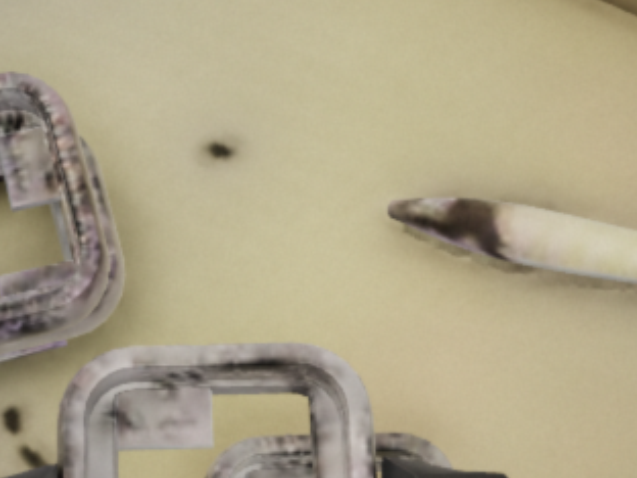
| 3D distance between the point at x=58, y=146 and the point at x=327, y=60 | 0.07m |
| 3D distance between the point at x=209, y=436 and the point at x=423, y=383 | 0.07m |
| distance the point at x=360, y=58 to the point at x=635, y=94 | 0.06m |
